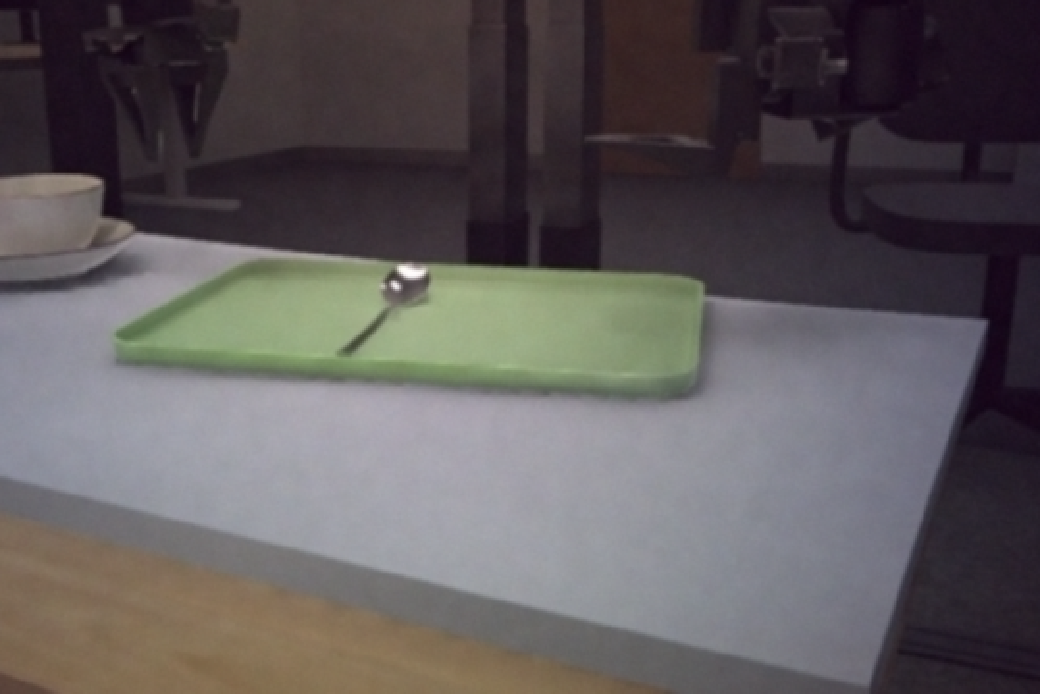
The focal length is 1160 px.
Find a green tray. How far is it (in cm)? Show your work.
Location: (634, 319)
Edge pixels: (144, 314), (700, 338)
Apparent size = √((700 - 144)² + (338 - 314)²) = 557 px
Real size ≈ 38.6 cm
Distance from the camera = focal length · real size / apparent size = 1160 · 38.6 / 557 = 80.4 cm
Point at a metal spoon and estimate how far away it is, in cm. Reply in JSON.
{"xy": [411, 280], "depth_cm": 89.4}
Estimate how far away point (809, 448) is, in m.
0.588
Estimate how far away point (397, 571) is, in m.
0.463
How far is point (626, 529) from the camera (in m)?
0.499
